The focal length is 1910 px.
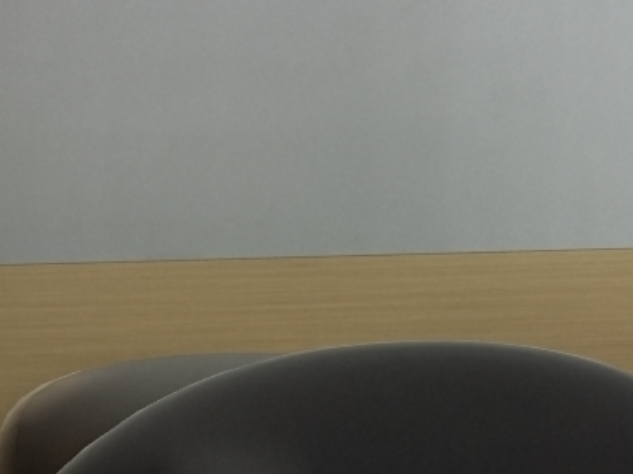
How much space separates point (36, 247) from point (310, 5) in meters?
0.085

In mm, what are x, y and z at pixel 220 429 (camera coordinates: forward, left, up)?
(194, 10, -20)

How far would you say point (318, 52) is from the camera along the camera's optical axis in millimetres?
427

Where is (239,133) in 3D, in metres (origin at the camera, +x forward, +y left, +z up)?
(0.434, 0.017, 0.024)

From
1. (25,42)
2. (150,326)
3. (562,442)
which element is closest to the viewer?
(562,442)

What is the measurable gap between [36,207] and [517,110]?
0.112m

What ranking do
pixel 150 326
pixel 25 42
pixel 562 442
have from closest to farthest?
pixel 562 442 < pixel 150 326 < pixel 25 42

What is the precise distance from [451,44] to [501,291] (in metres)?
0.126

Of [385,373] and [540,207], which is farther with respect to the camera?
[540,207]

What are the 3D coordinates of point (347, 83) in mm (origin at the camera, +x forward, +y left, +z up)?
(431, -7, 35)

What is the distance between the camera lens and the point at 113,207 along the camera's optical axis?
439mm

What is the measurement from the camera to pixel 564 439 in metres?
0.193

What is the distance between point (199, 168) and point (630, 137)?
100 millimetres

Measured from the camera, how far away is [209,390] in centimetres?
20.3

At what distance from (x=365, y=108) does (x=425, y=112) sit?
14 millimetres

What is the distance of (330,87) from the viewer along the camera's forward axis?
43.1 cm

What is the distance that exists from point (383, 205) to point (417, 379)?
0.245 metres

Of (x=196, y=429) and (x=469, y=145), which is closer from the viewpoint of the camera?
(x=196, y=429)

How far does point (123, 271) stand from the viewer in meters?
0.320

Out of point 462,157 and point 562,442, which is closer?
point 562,442

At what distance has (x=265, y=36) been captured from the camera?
0.425 meters

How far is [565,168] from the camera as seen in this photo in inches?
17.49

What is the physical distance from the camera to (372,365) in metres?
0.204
